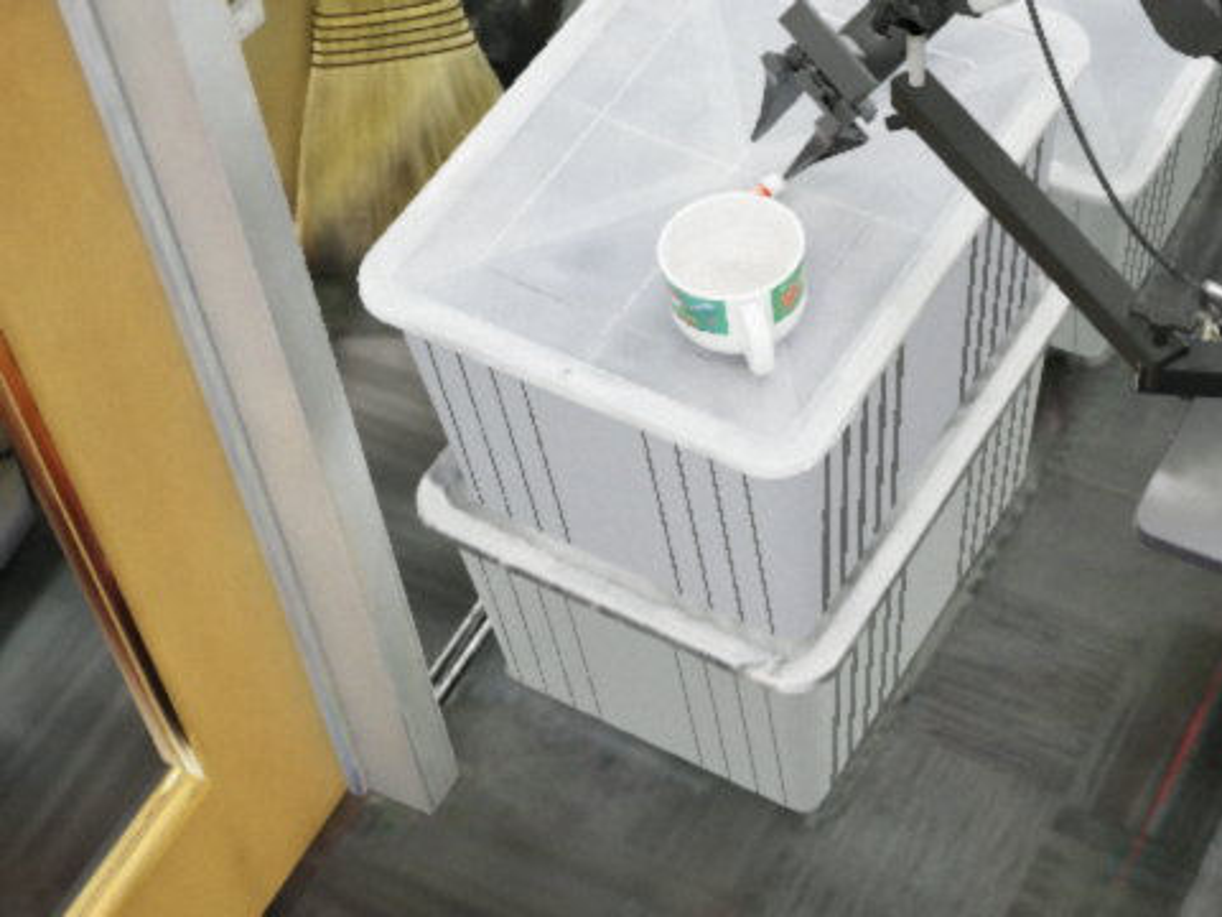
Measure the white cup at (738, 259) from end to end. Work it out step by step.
Real size ≈ 13.4 cm
Edge pixels: (695, 343), (770, 198)
Size in pixels = sqrt((770 - 695)^2 + (343 - 198)^2) = 163 px
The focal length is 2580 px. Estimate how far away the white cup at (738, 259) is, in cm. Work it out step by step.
Depth = focal length * real size / size in pixels = 2580 * 13.4 / 163 = 212.1 cm
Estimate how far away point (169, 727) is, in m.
2.252
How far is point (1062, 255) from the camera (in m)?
1.361
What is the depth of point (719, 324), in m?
2.069
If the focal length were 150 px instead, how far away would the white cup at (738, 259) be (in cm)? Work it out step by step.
Depth = focal length * real size / size in pixels = 150 * 13.4 / 163 = 12.3 cm
